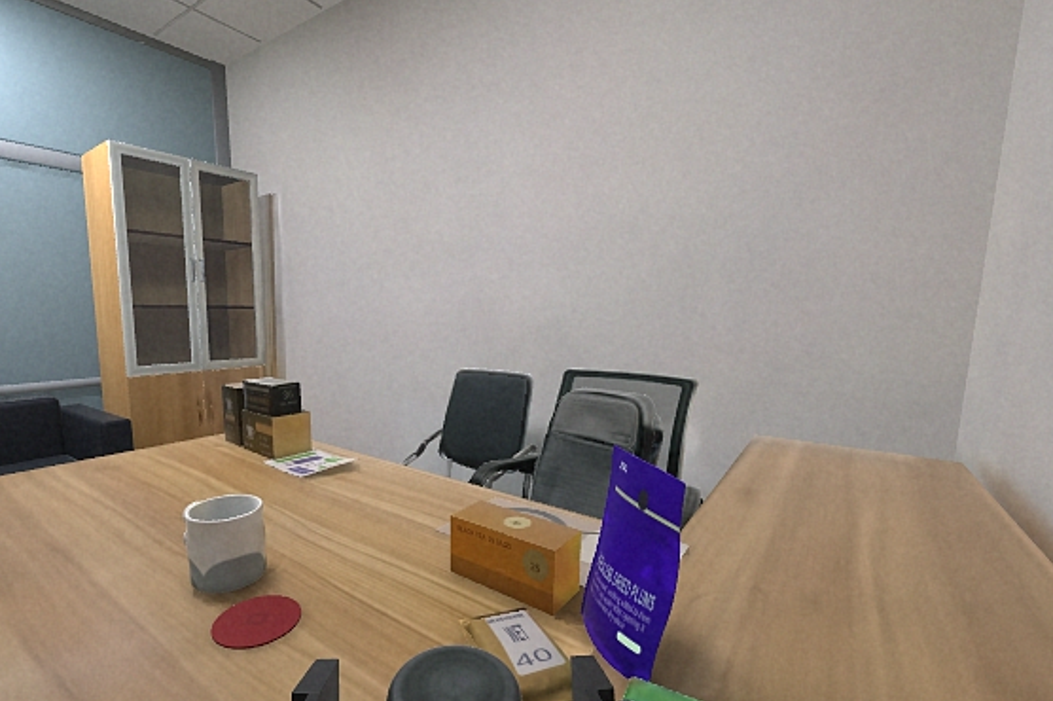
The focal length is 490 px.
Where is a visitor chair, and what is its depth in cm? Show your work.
Pixel: (487, 419)
Endpoints: (463, 367), (469, 467)
Size in the image = √((469 − 463)² + (467 − 367)²) = 100 px
Real size ≈ 43.2 cm
Depth = focal length × real size ÷ size in the image = 490 × 43.2 ÷ 100 = 211.7 cm
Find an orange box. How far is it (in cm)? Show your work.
Pixel: (512, 550)
Endpoints: (451, 537), (579, 576)
Size in the image = √((579 − 451)² + (576 − 537)²) = 134 px
Real size ≈ 16.6 cm
Depth = focal length × real size ÷ size in the image = 490 × 16.6 ÷ 134 = 60.7 cm
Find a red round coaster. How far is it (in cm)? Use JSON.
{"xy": [258, 614], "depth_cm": 54.9}
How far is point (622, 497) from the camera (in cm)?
51.2
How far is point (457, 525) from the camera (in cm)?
62.9
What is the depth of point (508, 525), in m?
0.60
